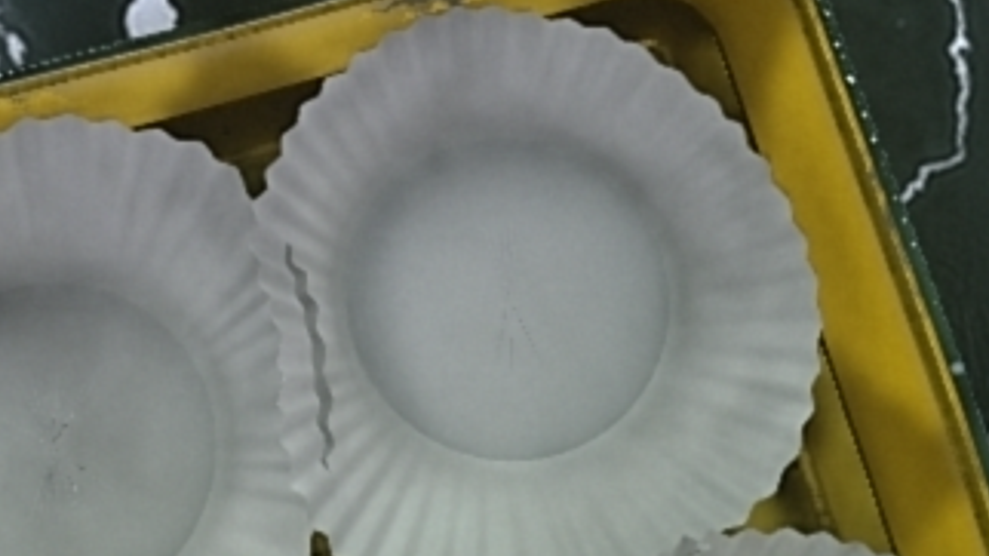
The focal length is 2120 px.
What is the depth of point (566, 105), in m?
0.341
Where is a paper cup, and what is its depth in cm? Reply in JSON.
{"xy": [542, 271], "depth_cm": 34.1}
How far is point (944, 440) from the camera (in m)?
0.297
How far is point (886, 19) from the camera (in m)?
0.355
